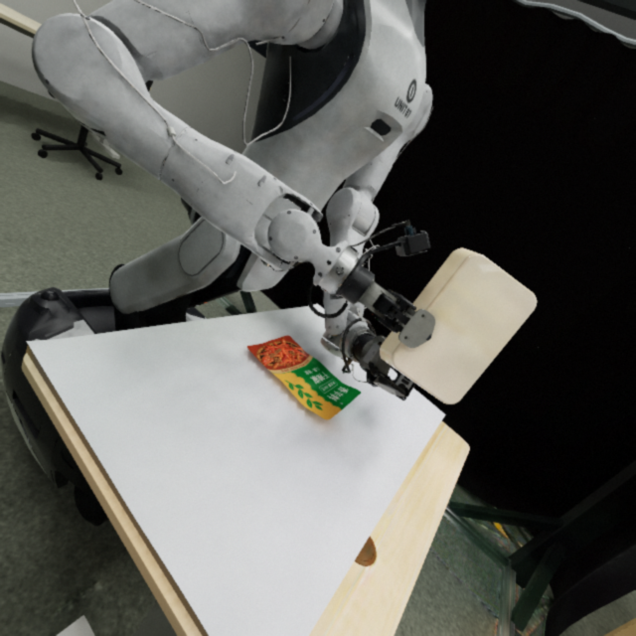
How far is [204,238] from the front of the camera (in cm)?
81.0

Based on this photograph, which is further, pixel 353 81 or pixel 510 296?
pixel 353 81

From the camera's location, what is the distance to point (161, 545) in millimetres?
379

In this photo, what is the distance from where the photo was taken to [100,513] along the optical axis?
0.887 meters

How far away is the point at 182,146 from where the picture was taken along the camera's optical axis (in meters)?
0.450

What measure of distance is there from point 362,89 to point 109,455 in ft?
2.133

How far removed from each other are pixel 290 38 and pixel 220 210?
26.7cm

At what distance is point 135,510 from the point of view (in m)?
0.394

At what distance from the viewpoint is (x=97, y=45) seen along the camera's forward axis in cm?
38.8

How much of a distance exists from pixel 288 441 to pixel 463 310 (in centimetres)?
35.0

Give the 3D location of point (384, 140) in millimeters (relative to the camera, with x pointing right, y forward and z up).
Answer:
(135, 731, 362)

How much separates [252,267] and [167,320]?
0.449 metres

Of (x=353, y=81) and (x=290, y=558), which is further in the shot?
(x=353, y=81)

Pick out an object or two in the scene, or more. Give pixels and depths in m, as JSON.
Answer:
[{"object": "cream bin", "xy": [469, 340], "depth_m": 0.538}]

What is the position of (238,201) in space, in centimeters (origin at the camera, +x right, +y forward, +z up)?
(-10.7, 47.8, 15.6)

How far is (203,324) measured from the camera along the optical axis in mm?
749

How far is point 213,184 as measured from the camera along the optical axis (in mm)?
466

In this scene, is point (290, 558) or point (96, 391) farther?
point (96, 391)
